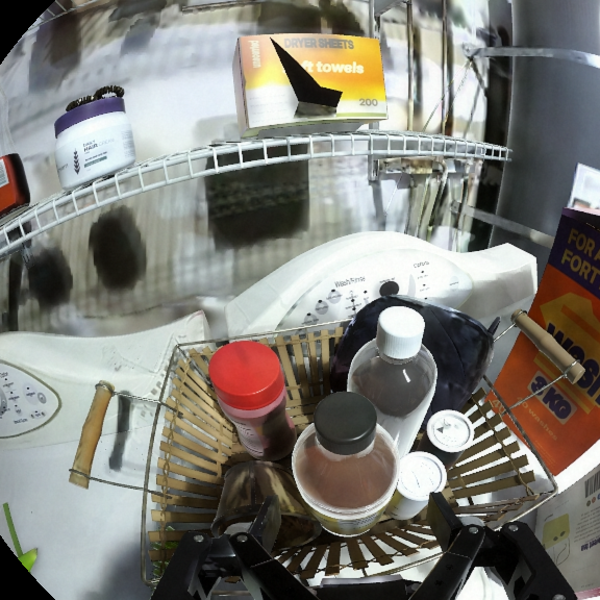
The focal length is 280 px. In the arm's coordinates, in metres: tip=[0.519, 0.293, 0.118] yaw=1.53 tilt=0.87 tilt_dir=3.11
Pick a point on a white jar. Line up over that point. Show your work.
White jar: pixel (111, 131)
Where the gripper would land: (349, 527)
Gap right in the image ≈ -0.242 m
Gap up in the image ≈ 0.204 m
Image right, in the arm's axes = (cos(yaw), sin(yaw)) = (cos(1.53), sin(1.53)) = (0.041, 0.999)
Image up, in the arm's axes = (-sin(yaw), cos(yaw)) = (-0.999, 0.041)
Move = gap right × image right + gap up × image up = -0.242 × (0.041, 0.999) + 0.204 × (-0.999, 0.041) = (-0.214, -0.233) m
Goal = tip + move = (0.519, 0.293) + (-0.214, -0.233) = (0.305, 0.060) m
Distance to move = √((-0.214)² + (-0.233)²) = 0.316 m
Lined up before the move (within 0.02 m)? 0.316 ≥ 0.02, so no
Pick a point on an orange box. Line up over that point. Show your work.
Orange box: pixel (336, 67)
Where the gripper would land: (349, 527)
Gap right in the image ≈ -0.013 m
Gap up in the image ≈ 0.331 m
Image right, in the arm's axes = (cos(yaw), sin(yaw)) = (cos(1.53), sin(1.53)) = (0.041, 0.999)
Image up, in the arm's axes = (-sin(yaw), cos(yaw)) = (-0.999, 0.041)
Move = gap right × image right + gap up × image up = -0.013 × (0.041, 0.999) + 0.331 × (-0.999, 0.041) = (-0.331, 0.001) m
Goal = tip + move = (0.519, 0.293) + (-0.331, 0.001) = (0.188, 0.294) m
Distance to move = √((-0.331)² + 0.001²) = 0.331 m
Lined up before the move (within 0.02 m)? 0.331 ≥ 0.02, so no
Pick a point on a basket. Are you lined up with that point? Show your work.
Basket: pixel (95, 415)
Where the gripper would land: (349, 527)
Gap right in the image ≈ -0.227 m
Gap up in the image ≈ 0.034 m
Image right, in the arm's axes = (cos(yaw), sin(yaw)) = (cos(1.53), sin(1.53)) = (0.041, 0.999)
Image up, in the arm's axes = (-sin(yaw), cos(yaw)) = (-0.999, 0.041)
Move = gap right × image right + gap up × image up = -0.227 × (0.041, 0.999) + 0.034 × (-0.999, 0.041) = (-0.043, -0.225) m
Goal = tip + move = (0.519, 0.293) + (-0.043, -0.225) = (0.476, 0.068) m
Distance to move = √((-0.043)² + (-0.225)²) = 0.229 m
Lined up (within 0.02 m)? 0.229 ≥ 0.02, so no
